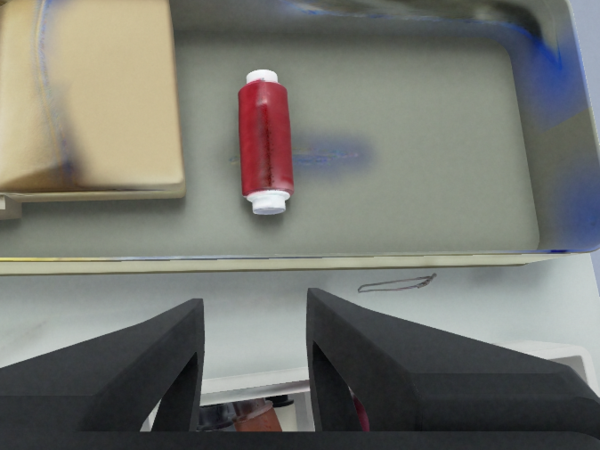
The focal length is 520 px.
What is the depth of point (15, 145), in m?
0.19
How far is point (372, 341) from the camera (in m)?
0.07
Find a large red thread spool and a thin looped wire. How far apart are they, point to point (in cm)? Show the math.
Large red thread spool: at (271, 109), depth: about 20.9 cm
Thin looped wire: at (430, 279), depth: about 21.9 cm
Gap in the image plane: about 9.7 cm
Depth gap = 21.9 - 20.9 = 1.0 cm
Total distance = sqrt(gap in the image plane^2 + depth gap^2) = sqrt(9.7^2 + 1.0^2) = 9.8 cm
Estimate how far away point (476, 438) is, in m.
0.05
